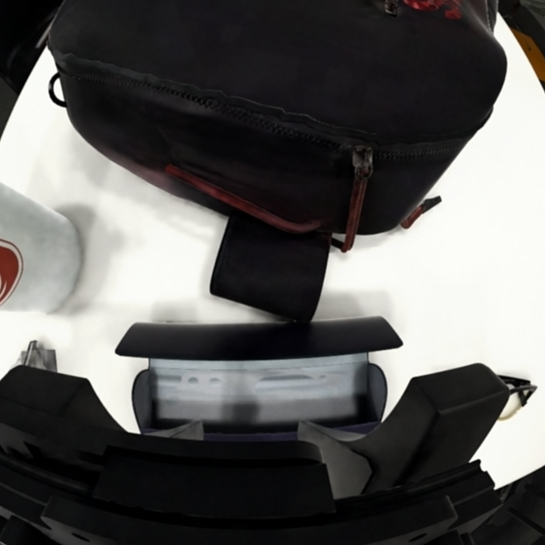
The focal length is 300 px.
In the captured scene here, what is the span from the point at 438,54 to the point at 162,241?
222mm

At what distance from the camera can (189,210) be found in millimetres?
219

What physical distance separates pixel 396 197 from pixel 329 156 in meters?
0.049

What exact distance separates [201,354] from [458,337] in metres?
0.210

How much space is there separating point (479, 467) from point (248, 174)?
0.455ft

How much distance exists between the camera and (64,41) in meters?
0.093

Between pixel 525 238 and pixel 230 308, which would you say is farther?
pixel 525 238

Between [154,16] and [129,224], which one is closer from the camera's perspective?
[154,16]

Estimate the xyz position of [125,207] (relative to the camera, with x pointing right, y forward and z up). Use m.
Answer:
(-0.119, 0.217, 0.052)

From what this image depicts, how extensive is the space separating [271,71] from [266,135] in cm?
2.8

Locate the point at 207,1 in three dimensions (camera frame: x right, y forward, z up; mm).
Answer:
(-27, 95, 125)

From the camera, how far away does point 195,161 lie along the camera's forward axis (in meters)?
0.135

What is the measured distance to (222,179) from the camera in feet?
0.476

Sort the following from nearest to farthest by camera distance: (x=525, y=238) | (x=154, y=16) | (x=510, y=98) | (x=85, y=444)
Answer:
(x=85, y=444) → (x=154, y=16) → (x=525, y=238) → (x=510, y=98)

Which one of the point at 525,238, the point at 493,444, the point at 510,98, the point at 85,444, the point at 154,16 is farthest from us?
the point at 510,98

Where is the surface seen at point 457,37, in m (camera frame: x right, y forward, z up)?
(0.109, 0.108, 0.127)

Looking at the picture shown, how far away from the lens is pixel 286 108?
0.105 metres

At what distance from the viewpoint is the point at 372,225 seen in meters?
0.160

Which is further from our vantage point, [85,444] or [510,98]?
[510,98]

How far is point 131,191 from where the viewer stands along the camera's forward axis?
218mm

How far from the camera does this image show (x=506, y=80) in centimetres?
26.7

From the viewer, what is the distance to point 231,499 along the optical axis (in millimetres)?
28

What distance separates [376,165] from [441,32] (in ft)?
0.315
